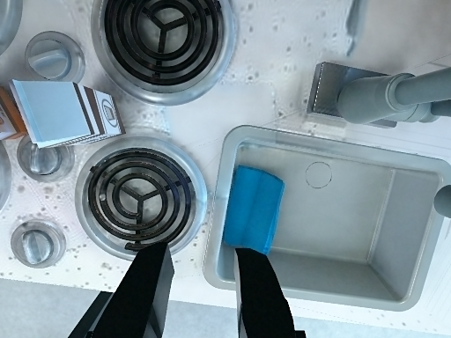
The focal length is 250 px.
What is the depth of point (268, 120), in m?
0.257
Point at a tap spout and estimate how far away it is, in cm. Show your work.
Position in the image: (421, 90)
Edges: (421, 74), (425, 102)
Span in pixels = sqrt((425 - 421)**2 + (102 - 74)**2) = 28 px
Real span ~ 1.8 cm
Distance = focal length * real span / span in pixels = 250 * 1.8 / 28 = 16.1 cm
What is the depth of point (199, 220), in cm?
25.6
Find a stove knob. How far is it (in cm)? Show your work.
Position in the image: (46, 58)
Edges: (42, 76), (58, 42)
Span in pixels = sqrt((58 - 42)**2 + (76 - 42)**2) = 38 px
Real span ~ 3.5 cm
Distance = focal length * real span / span in pixels = 250 * 3.5 / 38 = 23.0 cm
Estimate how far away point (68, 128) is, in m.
0.167
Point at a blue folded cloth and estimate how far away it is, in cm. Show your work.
Position in the image: (249, 204)
Edges: (229, 205), (278, 215)
Span in pixels = sqrt((278 - 229)**2 + (215 - 205)**2) = 50 px
Real span ~ 6.5 cm
Distance = focal length * real span / span in pixels = 250 * 6.5 / 50 = 32.5 cm
